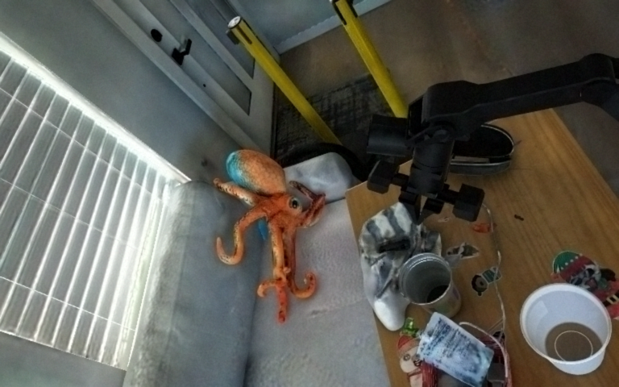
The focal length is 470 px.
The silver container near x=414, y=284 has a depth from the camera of 0.9 m.
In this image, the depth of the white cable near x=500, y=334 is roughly 0.7 m.
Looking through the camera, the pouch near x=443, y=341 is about 0.8 m away.
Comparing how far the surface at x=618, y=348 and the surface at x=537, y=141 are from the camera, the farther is the surface at x=537, y=141.
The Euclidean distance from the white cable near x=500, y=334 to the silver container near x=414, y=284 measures 0.2 m.
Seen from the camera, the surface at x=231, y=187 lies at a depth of 1.8 m.
